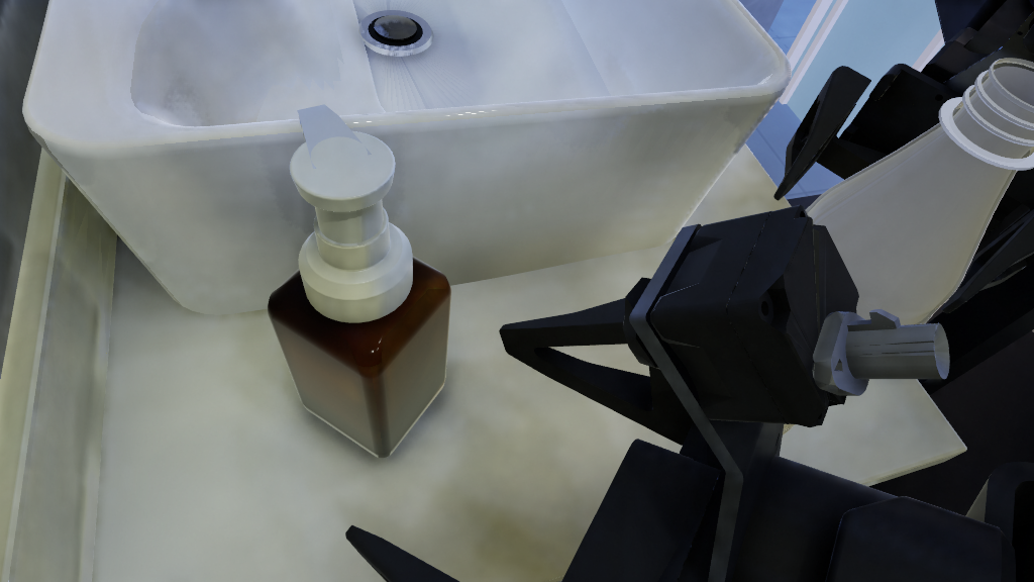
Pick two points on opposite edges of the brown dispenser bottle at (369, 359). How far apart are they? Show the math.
Physical size ~ 7.4 cm
Opposite edges: (288, 369), (447, 351)
Size in the image = sqrt((447 - 288)**2 + (369 - 351)**2) = 160 px
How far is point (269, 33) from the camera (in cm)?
37.0
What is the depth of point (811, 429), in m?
0.355
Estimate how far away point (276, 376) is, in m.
0.330
